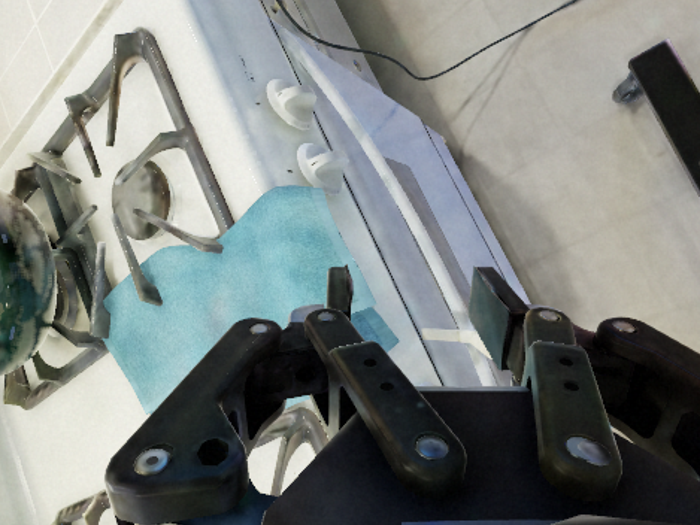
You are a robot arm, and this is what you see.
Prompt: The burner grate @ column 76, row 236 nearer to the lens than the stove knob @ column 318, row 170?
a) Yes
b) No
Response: b)

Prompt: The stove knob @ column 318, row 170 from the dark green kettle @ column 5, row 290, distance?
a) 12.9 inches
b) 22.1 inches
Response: a)

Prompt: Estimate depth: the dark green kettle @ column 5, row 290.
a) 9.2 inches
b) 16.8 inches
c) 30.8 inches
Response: b)

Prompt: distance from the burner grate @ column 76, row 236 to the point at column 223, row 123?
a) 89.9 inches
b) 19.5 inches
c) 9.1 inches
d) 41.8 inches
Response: c)

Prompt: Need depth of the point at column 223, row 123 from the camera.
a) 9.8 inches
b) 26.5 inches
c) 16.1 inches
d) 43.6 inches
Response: c)

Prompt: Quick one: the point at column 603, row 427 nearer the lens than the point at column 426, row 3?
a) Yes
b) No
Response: a)

